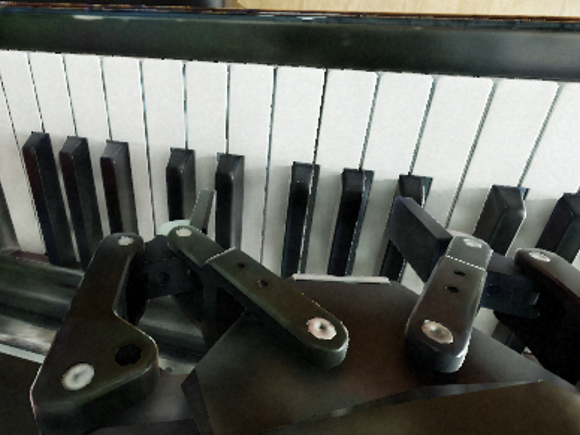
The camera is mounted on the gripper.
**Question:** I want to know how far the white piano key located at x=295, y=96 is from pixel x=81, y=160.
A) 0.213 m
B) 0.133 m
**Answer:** B)

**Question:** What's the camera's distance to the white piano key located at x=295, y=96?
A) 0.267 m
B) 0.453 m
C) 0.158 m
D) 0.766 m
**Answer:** C)

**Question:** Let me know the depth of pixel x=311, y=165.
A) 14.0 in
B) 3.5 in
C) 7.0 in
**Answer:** C)

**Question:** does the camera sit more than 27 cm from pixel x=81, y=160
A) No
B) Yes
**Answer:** A)

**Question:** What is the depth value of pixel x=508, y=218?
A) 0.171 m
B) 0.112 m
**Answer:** A)

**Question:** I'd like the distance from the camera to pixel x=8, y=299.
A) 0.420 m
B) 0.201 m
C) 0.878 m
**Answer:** B)

